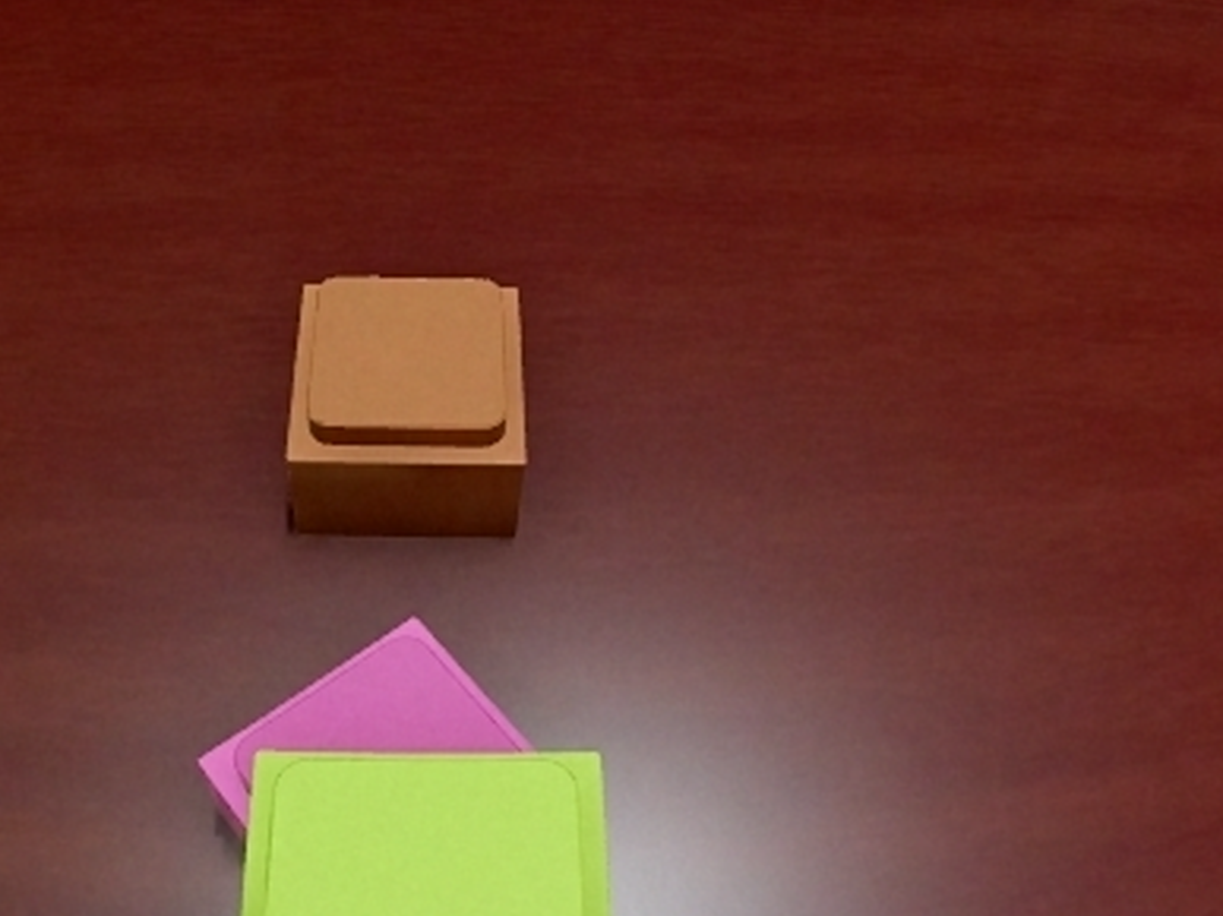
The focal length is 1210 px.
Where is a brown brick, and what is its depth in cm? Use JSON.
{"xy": [444, 380], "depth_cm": 16.1}
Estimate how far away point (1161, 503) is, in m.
0.177
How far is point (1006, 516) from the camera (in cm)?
17.6
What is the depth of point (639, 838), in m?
0.143
